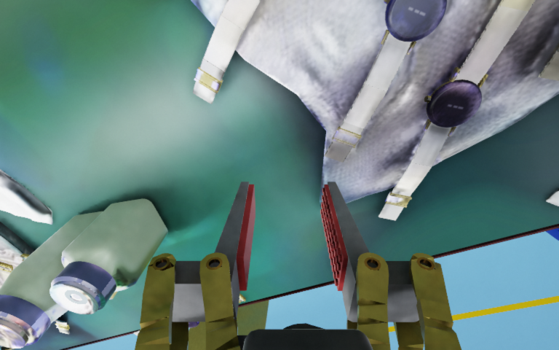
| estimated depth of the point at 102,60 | 231 millimeters |
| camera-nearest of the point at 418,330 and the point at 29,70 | The point at 418,330 |
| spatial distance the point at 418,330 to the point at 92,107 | 297 millimeters |
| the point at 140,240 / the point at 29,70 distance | 179 millimeters |
